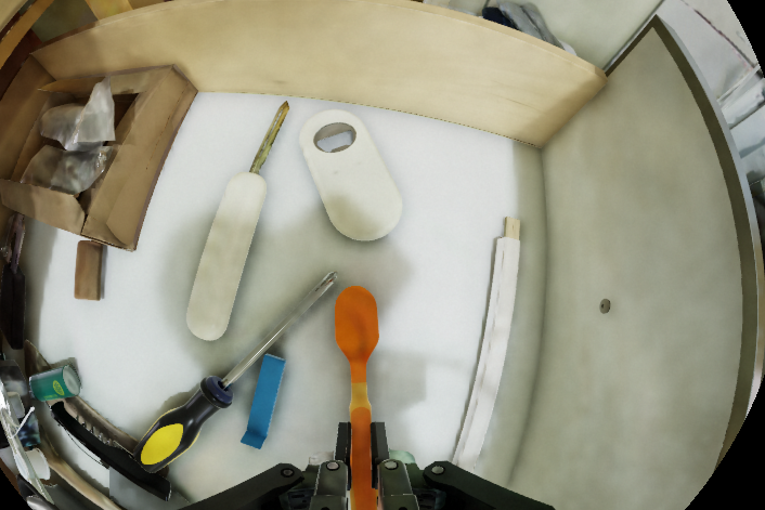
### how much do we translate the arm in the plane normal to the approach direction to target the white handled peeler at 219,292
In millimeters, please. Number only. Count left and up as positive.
(+85, +78)

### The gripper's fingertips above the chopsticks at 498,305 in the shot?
no

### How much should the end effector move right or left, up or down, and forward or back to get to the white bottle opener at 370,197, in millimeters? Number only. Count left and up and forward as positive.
(-5, +138, +41)

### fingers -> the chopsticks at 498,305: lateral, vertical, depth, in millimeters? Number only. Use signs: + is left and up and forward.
(-91, +66, +35)

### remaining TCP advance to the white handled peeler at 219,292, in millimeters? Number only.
18

